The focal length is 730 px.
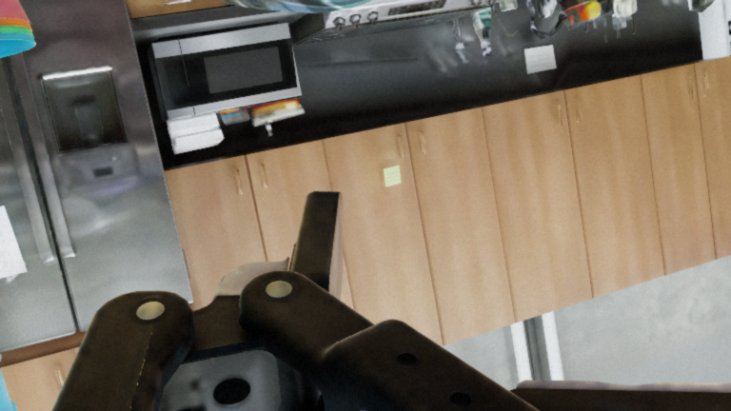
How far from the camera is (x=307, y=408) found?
0.118 m

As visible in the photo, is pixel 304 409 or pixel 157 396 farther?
pixel 304 409

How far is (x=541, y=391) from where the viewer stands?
0.095 m

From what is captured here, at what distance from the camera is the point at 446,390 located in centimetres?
8.4

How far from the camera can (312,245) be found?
0.425 feet

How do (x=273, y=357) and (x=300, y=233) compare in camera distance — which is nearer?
(x=273, y=357)

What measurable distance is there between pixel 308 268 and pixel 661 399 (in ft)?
0.188

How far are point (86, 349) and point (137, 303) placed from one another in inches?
0.47

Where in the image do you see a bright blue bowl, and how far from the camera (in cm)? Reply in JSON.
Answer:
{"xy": [13, 44], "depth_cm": 64.5}

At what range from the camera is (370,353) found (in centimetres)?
9.0

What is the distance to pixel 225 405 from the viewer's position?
11.1 cm

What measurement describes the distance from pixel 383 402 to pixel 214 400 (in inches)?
1.41

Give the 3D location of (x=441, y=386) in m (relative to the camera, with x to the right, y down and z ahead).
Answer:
(0.009, 0.021, 0.085)

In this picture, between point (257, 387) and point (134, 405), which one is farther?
point (257, 387)

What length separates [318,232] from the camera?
0.134m

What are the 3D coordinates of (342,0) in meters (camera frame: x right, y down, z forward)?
(-0.015, -0.134, 0.477)

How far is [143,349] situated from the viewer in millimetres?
99
